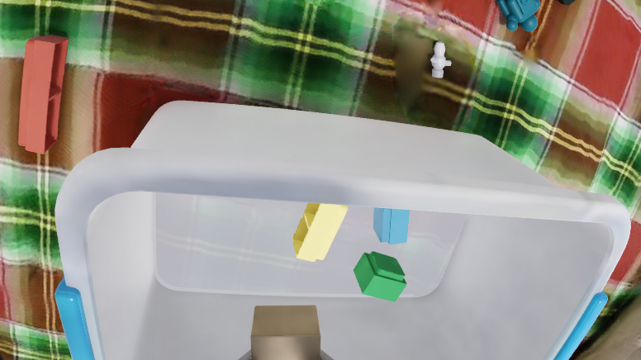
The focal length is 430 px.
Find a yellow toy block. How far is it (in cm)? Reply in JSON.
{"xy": [311, 234], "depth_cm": 27.1}
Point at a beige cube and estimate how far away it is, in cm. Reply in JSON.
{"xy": [288, 333], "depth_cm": 15.5}
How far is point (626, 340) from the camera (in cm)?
36.3
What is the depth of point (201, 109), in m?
0.227
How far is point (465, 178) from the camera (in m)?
0.150
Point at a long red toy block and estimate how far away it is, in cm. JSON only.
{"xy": [39, 133], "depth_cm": 22.1}
